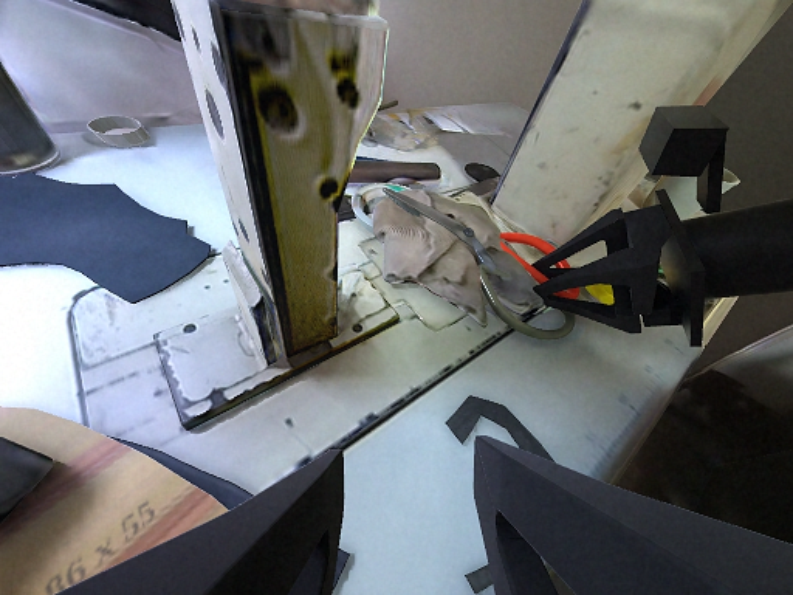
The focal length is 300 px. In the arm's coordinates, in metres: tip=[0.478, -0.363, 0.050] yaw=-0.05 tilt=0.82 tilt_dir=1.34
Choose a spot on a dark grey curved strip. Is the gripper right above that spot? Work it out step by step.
Dark grey curved strip: pixel (518, 433)
Spot straight below the gripper: (361, 513)
Offset right in the image ≈ 0.096 m
Offset up in the image ≈ 0.043 m
Image right, in the arm's axes = (cos(yaw), sin(yaw)) = (cos(-0.05), sin(-0.05)) = (0.999, -0.050)
Image up, in the arm's axes = (-sin(yaw), cos(yaw)) = (0.050, 0.999)
Move = offset right · image right + offset up · image up = 0.096 · (0.999, -0.050) + 0.043 · (0.050, 0.999) = (0.098, 0.038) m
Target = tip + move = (0.478, -0.363) + (0.098, 0.038) = (0.576, -0.325) m
Distance to move = √(0.098² + 0.038²) = 0.105 m
Lined up (within 0.02 m)? 0.105 ≥ 0.02, so no
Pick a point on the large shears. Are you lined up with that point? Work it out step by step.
Large shears: pixel (519, 326)
Spot straight below the gripper: (361, 513)
Offset right in the image ≈ 0.113 m
Offset up in the image ≈ 0.119 m
Image right, in the arm's axes = (cos(yaw), sin(yaw)) = (cos(-0.05), sin(-0.05)) = (0.999, -0.050)
Image up, in the arm's axes = (-sin(yaw), cos(yaw)) = (0.050, 0.999)
Move = offset right · image right + offset up · image up = 0.113 · (0.999, -0.050) + 0.119 · (0.050, 0.999) = (0.119, 0.113) m
Target = tip + move = (0.478, -0.363) + (0.119, 0.113) = (0.597, -0.250) m
Distance to move = √(0.119² + 0.113²) = 0.164 m
Lined up (within 0.02 m)? 0.164 ≥ 0.02, so no
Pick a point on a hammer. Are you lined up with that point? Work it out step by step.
Hammer: pixel (375, 168)
Spot straight below the gripper: (361, 513)
Offset right in the image ≈ -0.009 m, after correcting for the viewing angle (in raw pixels, the point is right of the landing spot)
Offset up in the image ≈ 0.312 m
Image right, in the arm's axes = (cos(yaw), sin(yaw)) = (cos(-0.05), sin(-0.05)) = (0.999, -0.050)
Image up, in the arm's axes = (-sin(yaw), cos(yaw)) = (0.050, 0.999)
Move = offset right · image right + offset up · image up = -0.009 · (0.999, -0.050) + 0.312 · (0.050, 0.999) = (0.007, 0.312) m
Target = tip + move = (0.478, -0.363) + (0.007, 0.312) = (0.485, -0.051) m
Distance to move = √(0.007² + 0.312²) = 0.312 m
Lined up (within 0.02 m)? 0.312 ≥ 0.02, so no
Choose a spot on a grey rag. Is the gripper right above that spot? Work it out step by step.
Grey rag: pixel (449, 257)
Spot straight below the gripper: (361, 513)
Offset right in the image ≈ 0.058 m
Offset up in the image ≈ 0.169 m
Image right, in the arm's axes = (cos(yaw), sin(yaw)) = (cos(-0.05), sin(-0.05)) = (0.999, -0.050)
Image up, in the arm's axes = (-sin(yaw), cos(yaw)) = (0.050, 0.999)
Move = offset right · image right + offset up · image up = 0.058 · (0.999, -0.050) + 0.169 · (0.050, 0.999) = (0.066, 0.166) m
Target = tip + move = (0.478, -0.363) + (0.066, 0.166) = (0.544, -0.197) m
Distance to move = √(0.066² + 0.166²) = 0.179 m
Lined up (within 0.02 m)? 0.179 ≥ 0.02, so no
